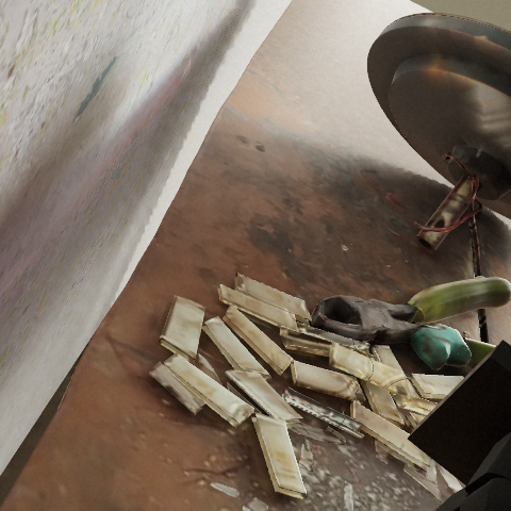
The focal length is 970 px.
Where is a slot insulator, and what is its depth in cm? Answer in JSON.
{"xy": [263, 341], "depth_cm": 44.8}
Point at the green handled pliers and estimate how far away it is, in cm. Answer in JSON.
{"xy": [441, 352], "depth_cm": 48.5}
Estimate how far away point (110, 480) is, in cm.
34.6
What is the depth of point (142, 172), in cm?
90.7
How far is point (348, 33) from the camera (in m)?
0.950
